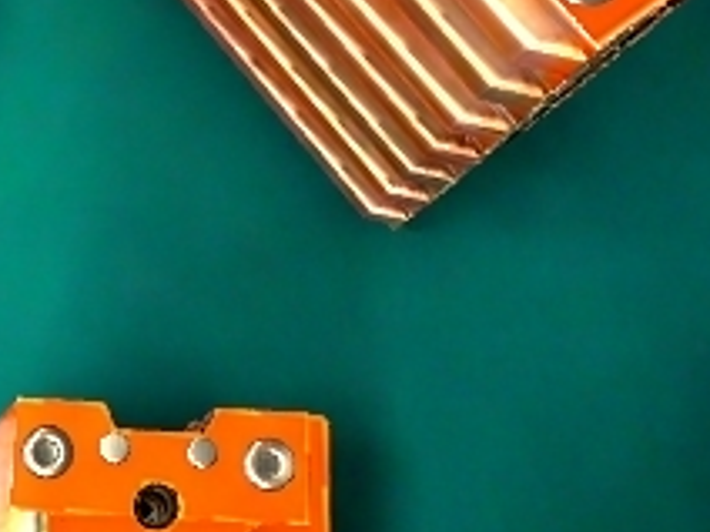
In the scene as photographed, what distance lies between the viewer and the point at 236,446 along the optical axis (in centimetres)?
18.9

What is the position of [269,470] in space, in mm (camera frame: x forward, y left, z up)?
(192, 16, -35)

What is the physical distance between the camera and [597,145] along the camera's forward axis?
0.889ft

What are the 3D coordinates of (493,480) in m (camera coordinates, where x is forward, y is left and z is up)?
(0.248, -0.027, -0.045)

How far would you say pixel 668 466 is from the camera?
0.258m

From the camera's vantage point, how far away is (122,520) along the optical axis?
183mm

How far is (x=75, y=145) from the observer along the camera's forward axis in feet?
0.789

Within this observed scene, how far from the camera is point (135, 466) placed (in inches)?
7.26

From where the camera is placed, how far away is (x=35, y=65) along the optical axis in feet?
0.794

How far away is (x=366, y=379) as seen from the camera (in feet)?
0.806

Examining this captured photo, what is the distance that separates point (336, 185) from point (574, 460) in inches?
3.04

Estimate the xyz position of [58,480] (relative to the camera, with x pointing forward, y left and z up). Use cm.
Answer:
(18.1, 5.0, -3.7)

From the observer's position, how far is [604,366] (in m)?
0.259
